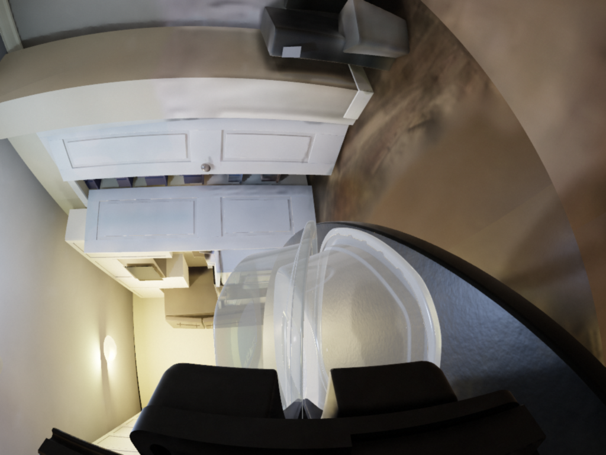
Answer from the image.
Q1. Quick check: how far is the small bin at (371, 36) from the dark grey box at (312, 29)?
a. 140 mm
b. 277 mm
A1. b.

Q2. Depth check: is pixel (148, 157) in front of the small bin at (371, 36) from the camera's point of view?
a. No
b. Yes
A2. a.

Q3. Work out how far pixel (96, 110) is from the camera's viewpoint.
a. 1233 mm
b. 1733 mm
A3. a.

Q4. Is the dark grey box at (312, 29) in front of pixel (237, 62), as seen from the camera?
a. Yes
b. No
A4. a.

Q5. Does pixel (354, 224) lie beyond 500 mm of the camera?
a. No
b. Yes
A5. a.

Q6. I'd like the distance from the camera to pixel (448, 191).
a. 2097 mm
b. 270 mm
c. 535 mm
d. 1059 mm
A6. d.

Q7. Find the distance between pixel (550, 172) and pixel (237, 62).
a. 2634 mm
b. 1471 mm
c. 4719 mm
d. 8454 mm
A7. b.

